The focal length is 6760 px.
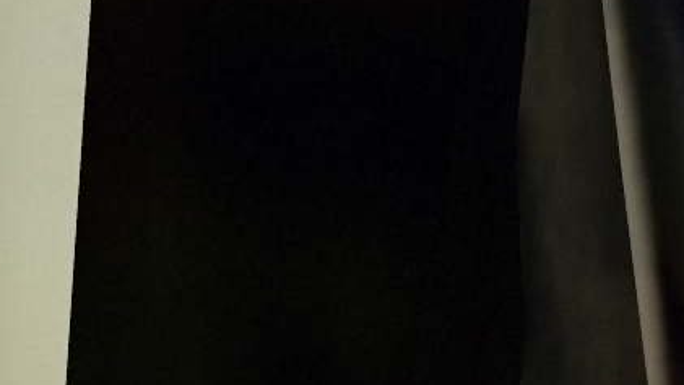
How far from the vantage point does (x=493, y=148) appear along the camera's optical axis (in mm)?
612

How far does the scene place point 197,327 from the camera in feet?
1.951

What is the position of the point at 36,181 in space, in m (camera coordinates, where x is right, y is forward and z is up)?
(-0.011, 0.241, 0.000)

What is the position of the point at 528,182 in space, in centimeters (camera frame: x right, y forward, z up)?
(1.8, 65.3, 0.1)

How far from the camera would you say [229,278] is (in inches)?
23.52

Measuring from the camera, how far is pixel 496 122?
0.614 metres

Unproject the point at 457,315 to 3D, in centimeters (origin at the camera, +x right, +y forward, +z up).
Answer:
(1.0, 59.8, -1.1)

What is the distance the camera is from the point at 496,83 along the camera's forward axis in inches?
24.29

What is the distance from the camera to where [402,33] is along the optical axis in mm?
611

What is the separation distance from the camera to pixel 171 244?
600 mm

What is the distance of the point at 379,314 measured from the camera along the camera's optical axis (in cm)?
59.7

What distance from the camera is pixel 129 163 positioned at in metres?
0.605
